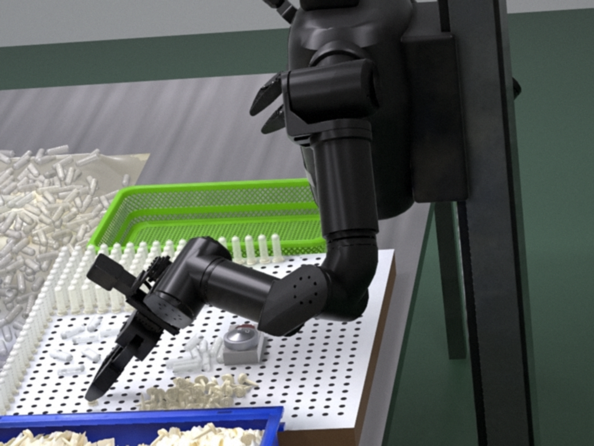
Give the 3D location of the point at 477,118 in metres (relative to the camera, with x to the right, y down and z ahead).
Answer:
(0.282, -0.162, 3.571)

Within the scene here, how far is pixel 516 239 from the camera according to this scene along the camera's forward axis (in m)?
3.649

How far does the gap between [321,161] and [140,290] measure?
0.442 m

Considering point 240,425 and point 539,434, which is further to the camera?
point 539,434

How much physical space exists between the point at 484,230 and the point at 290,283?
1.448ft

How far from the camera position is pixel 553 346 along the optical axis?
538.2 cm

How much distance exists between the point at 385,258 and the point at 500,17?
28.76 inches

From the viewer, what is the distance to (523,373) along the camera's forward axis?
3.744 metres

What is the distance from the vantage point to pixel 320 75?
3390mm

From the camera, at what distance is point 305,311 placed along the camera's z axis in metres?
3.320

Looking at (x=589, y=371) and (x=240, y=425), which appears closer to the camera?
(x=240, y=425)

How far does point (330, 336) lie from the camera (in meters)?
3.850

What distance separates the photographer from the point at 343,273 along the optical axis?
131.33 inches

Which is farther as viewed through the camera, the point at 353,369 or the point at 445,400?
the point at 445,400

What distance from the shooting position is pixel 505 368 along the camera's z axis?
3.742 meters

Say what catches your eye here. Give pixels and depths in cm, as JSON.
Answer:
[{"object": "round metallic disc", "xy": [248, 337], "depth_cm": 379.1}, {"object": "green basket", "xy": [212, 220], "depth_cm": 447.9}]

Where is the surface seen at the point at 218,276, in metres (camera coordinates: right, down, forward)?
(-0.119, 0.081, 3.460)

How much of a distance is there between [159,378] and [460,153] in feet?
2.092
